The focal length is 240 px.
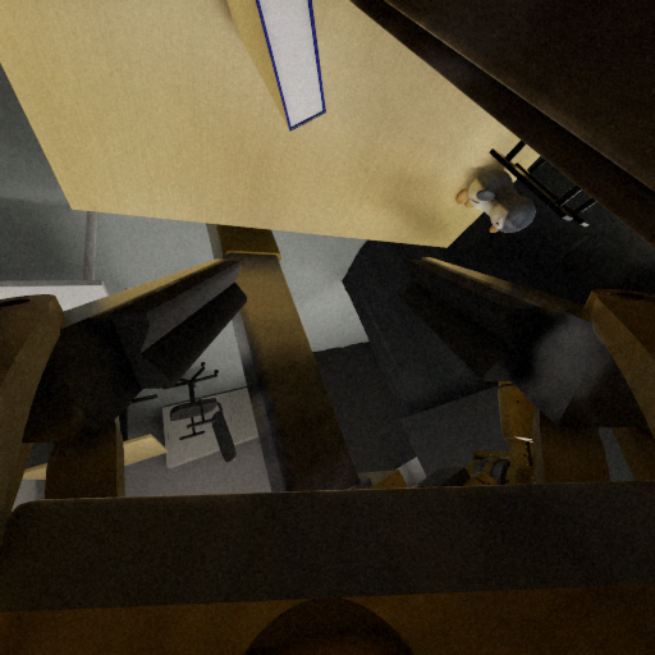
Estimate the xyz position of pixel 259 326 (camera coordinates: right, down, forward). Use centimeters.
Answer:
(-15.5, -0.1, 53.5)

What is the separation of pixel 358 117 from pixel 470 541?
24.27 inches

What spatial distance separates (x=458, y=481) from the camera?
21.66 inches

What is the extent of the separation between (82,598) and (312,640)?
13 millimetres

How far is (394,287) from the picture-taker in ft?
5.722

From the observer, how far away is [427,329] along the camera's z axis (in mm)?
1546

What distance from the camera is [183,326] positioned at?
70 millimetres

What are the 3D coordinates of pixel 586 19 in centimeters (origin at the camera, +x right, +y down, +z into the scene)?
(10.2, -12.1, 9.2)

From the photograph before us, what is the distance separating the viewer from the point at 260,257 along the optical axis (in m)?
0.648

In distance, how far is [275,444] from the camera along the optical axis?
43.2 centimetres

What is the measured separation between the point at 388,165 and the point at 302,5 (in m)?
0.478

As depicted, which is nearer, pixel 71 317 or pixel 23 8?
pixel 71 317

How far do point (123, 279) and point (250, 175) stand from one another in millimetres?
1450

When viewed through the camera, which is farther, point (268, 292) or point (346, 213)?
point (346, 213)

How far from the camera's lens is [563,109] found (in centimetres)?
10.0

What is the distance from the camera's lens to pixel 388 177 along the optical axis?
60.2 centimetres
